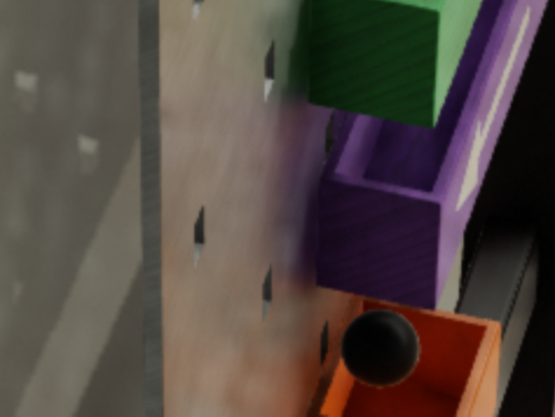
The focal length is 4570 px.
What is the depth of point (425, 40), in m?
0.95
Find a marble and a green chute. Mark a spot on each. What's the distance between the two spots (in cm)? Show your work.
Marble: pixel (389, 343), depth: about 103.3 cm
Green chute: pixel (364, 45), depth: about 95.6 cm
Gap across the image: about 6.7 cm
Depth gap = 103.3 - 95.6 = 7.7 cm
Straight-line distance = sqrt(gap across the image^2 + depth gap^2) = sqrt(6.7^2 + 7.7^2) = 10.2 cm
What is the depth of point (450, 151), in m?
1.01
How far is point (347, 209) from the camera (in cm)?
100.4
